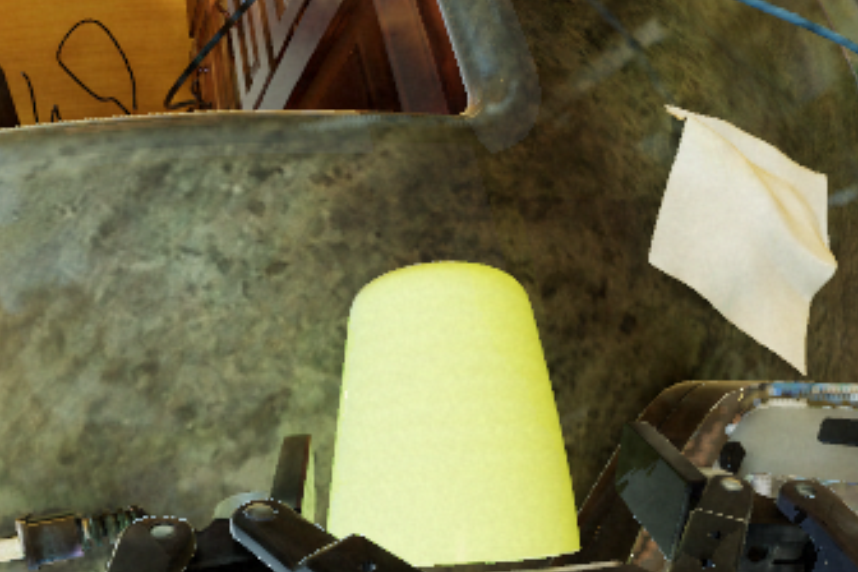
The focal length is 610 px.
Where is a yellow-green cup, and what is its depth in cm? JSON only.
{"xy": [453, 483], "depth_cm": 14.5}
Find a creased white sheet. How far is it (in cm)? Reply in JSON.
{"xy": [708, 241], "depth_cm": 28.7}
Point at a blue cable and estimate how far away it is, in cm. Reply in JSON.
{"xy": [836, 37], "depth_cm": 29.6}
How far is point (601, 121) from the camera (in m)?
0.284
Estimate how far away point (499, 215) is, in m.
0.247
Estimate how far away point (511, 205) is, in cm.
25.0
